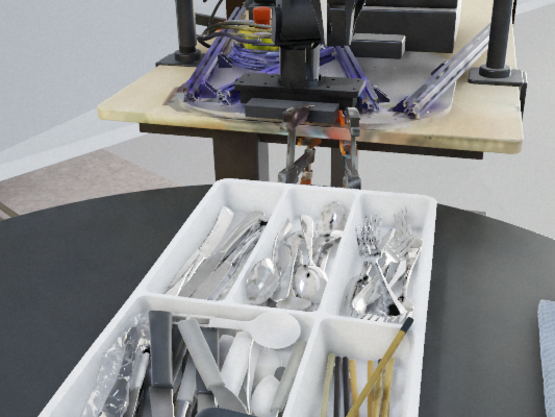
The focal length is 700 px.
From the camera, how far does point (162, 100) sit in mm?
1204

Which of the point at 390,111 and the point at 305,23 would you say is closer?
the point at 305,23

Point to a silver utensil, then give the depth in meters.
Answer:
[334,235], 0.840 meters

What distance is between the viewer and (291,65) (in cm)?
107.3

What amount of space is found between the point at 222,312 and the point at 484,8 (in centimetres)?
144.3

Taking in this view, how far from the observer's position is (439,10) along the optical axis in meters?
1.38

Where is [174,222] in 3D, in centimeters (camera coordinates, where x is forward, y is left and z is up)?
(93.3, 13.7, -1.9)

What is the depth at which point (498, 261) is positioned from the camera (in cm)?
83.1

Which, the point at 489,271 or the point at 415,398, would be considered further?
the point at 489,271

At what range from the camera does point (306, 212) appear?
926mm

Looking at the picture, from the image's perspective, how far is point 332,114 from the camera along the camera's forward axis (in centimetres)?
104.9

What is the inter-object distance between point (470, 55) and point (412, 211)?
0.54m

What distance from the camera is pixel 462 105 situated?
1154 mm

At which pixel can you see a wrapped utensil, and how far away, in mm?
(105, 393), 583 mm

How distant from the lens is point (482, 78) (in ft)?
4.15

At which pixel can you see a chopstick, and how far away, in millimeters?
[345,362], 656 millimeters

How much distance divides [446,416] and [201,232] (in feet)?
1.25

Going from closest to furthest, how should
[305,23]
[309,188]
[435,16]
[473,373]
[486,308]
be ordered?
[473,373] → [486,308] → [309,188] → [305,23] → [435,16]

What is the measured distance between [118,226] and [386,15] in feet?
2.50

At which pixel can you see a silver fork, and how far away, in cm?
(388,299), 71.2 cm

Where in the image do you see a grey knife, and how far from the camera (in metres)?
[195, 350], 0.631 metres

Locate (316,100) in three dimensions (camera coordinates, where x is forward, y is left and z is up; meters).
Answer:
(1.087, -0.059, 0.166)
